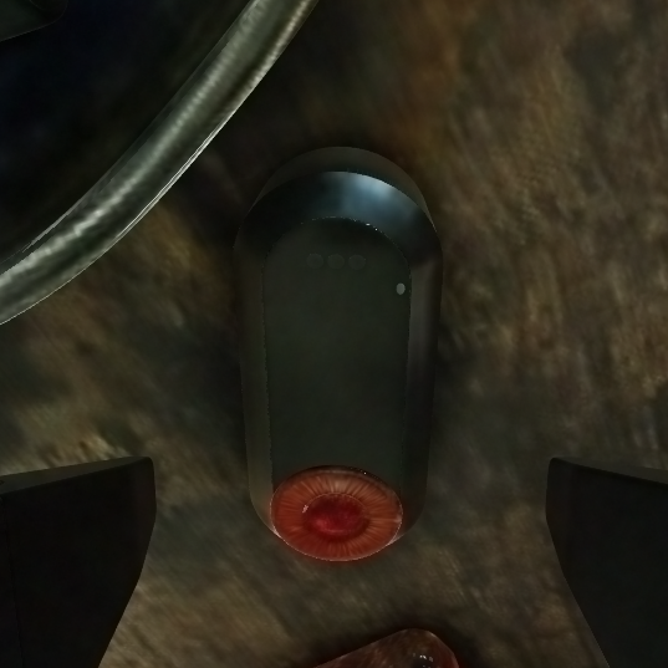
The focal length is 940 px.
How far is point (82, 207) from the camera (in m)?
0.141
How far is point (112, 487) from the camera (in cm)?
12.5
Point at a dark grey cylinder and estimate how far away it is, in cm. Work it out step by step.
Position in the image: (358, 387)
Endpoints: (239, 353), (436, 353)
Apparent size = 436 − 239 = 197 px
Actual size ≈ 3.9 cm
Distance = focal length × actual size ÷ apparent size = 940 × 3.9 ÷ 197 = 18.6 cm
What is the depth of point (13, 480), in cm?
10.9
